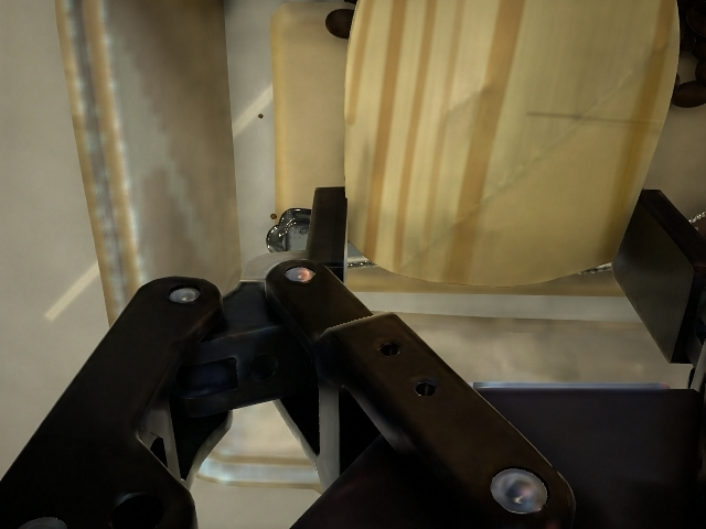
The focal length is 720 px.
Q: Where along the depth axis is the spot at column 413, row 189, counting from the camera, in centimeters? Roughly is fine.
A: It's roughly 15cm from the lens.
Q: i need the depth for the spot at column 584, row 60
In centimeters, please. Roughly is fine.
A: 14cm, roughly.
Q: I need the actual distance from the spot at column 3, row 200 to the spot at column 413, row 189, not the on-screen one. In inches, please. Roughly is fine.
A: Looks like 5in.
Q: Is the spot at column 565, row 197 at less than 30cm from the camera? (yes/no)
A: Yes
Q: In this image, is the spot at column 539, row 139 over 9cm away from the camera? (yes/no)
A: Yes
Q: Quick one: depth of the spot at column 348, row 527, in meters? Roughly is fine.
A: 0.08m.
